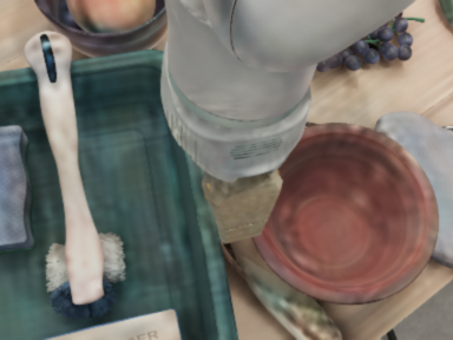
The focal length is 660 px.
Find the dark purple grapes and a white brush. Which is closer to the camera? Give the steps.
Dark purple grapes: at (369, 57), depth ≈ 68.9 cm
White brush: at (89, 292), depth ≈ 54.9 cm
Comparison: 54.9 < 68.9
Closer: white brush
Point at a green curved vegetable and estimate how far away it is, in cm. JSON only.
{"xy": [451, 15], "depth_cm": 72.4}
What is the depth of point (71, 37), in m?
0.61
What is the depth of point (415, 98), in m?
0.70
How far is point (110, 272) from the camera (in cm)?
57.4
